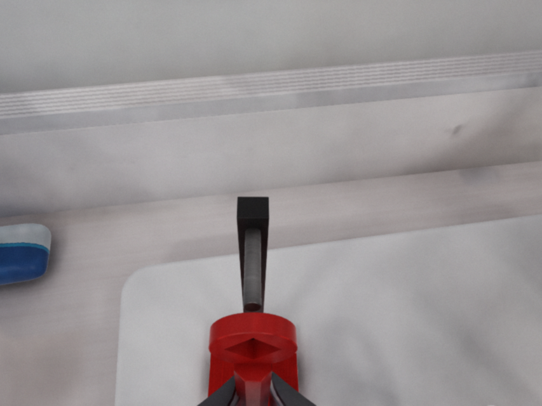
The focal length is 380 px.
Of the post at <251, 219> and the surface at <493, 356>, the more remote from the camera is the surface at <493, 356>.
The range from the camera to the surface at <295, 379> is 0.278 meters.
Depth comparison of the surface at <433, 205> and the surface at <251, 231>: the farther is the surface at <433, 205>.
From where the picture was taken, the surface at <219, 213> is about 0.444 meters away.
